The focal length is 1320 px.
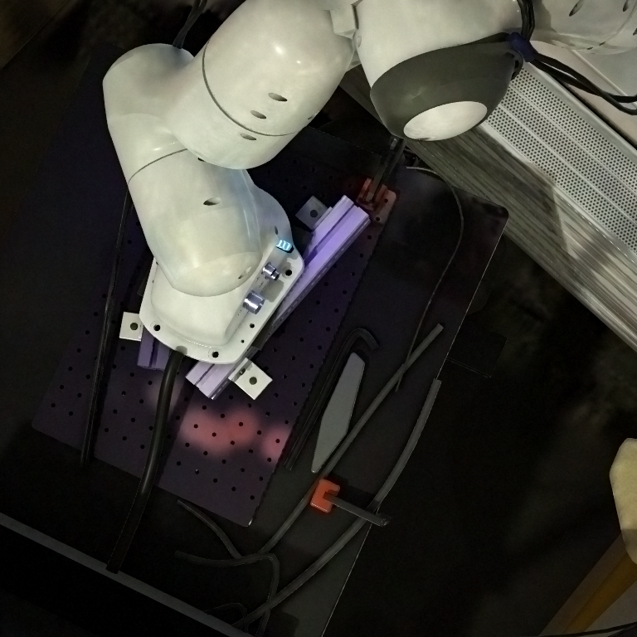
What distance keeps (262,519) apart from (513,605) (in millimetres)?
836

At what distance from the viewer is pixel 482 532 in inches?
92.18

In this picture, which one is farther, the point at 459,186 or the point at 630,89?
the point at 459,186

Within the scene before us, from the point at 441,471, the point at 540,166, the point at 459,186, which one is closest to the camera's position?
the point at 540,166

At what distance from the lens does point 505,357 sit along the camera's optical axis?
7.806 ft

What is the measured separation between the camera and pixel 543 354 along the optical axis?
7.787 ft

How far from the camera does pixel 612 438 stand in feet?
7.685

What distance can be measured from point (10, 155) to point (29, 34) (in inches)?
9.27

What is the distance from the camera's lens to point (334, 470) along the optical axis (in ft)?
5.372

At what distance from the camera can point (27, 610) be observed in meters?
1.508

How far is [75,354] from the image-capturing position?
1.676 metres

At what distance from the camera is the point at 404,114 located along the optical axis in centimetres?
102.0

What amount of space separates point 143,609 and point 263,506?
19.6 centimetres

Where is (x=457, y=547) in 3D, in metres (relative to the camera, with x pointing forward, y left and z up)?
(2.342, -0.246, -0.406)

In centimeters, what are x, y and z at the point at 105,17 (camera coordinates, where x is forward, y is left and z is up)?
(253.8, 40.9, 57.9)

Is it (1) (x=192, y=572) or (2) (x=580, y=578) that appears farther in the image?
(2) (x=580, y=578)

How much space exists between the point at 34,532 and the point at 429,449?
921mm

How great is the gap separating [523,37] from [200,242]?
14.60 inches

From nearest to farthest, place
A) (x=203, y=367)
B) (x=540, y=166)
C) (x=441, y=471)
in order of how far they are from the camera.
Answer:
1. (x=203, y=367)
2. (x=540, y=166)
3. (x=441, y=471)

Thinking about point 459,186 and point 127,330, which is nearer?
point 127,330

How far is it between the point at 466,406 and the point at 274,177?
0.834 metres

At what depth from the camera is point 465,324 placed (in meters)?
2.285

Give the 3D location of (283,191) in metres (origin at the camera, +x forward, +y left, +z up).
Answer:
(1.679, 0.045, 0.162)
